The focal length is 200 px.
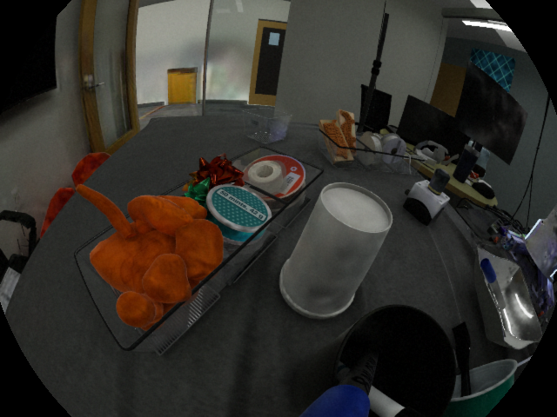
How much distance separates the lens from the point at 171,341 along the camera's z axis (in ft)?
0.457

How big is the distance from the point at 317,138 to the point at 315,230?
531 mm

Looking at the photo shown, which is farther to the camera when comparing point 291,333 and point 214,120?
point 214,120

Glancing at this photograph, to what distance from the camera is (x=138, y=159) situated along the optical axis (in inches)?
15.12

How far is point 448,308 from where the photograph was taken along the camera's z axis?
190mm

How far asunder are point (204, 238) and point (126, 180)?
0.299m

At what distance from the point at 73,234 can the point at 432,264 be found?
575 millimetres

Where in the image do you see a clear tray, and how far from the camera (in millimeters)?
[178,326], 141 millimeters

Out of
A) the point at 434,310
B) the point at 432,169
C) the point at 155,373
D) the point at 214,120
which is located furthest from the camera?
the point at 432,169

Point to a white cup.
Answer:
(310, 271)

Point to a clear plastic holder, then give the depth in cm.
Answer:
(265, 122), 45.6 cm

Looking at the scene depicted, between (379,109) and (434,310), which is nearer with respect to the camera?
(434,310)

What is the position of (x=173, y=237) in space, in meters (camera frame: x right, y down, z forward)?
(-0.098, 0.027, 0.170)

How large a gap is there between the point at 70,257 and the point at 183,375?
22.6cm

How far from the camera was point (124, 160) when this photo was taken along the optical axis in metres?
0.376

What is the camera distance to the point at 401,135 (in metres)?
0.967

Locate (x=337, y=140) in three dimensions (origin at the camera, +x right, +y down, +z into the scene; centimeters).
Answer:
(14.5, -16.8, 46.5)

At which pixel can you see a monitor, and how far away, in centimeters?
(476, 109), 57.9 centimeters

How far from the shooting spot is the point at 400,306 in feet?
0.306

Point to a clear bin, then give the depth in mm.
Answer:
(348, 160), 450 mm

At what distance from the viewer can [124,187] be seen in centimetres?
30.1

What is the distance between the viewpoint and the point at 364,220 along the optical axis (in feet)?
0.451
